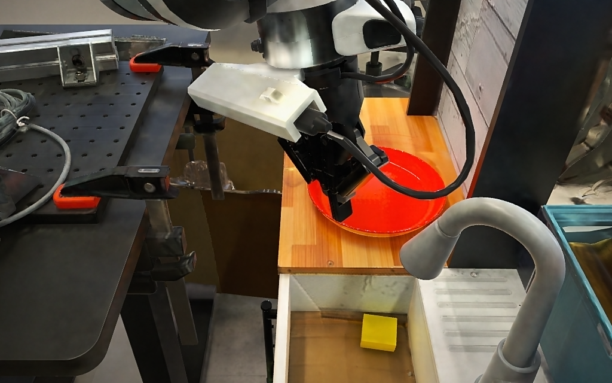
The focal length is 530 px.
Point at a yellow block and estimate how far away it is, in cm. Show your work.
Location: (376, 334)
Edges: (361, 330), (396, 335)
Size in pixels = √((396 − 361)² + (335 − 330)²) = 35 px
True size ≈ 4.1 cm
Depth = focal length × true size / size in pixels = 530 × 4.1 / 35 = 62.1 cm
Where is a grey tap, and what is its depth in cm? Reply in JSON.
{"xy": [523, 330], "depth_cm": 40.5}
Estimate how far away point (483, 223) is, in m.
0.377
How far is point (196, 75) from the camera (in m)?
0.686
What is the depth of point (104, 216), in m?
0.481
